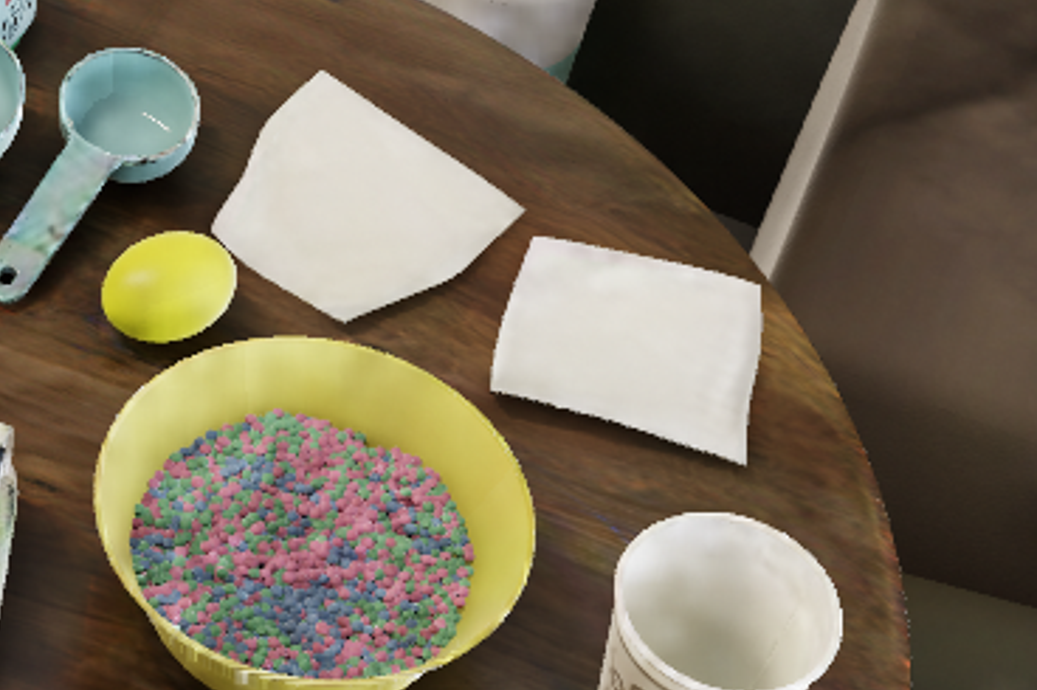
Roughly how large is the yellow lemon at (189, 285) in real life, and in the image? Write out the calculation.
True span: about 5.6 cm
Endpoints: (104, 285), (236, 285)
Apparent span = 236 - 104 = 132 px
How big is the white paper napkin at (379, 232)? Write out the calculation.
True span: about 11.2 cm
Endpoints: (253, 147), (448, 278)
Apparent span = sqrt((448 - 253)^2 + (278 - 147)^2) = 235 px
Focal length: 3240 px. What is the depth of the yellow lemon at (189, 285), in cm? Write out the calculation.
Distance = focal length * true span / apparent span = 3240 * 5.6 / 132 = 137.5 cm
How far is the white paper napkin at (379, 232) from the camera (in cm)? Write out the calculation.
Distance = focal length * true span / apparent span = 3240 * 11.2 / 235 = 154.4 cm
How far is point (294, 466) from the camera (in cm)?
134.2
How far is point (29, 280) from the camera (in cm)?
139.4
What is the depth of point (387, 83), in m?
1.53
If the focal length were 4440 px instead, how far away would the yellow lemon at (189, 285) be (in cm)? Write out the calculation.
Distance = focal length * true span / apparent span = 4440 * 5.6 / 132 = 188.4 cm
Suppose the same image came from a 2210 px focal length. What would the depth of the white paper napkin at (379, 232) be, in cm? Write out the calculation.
Distance = focal length * true span / apparent span = 2210 * 11.2 / 235 = 105.3 cm
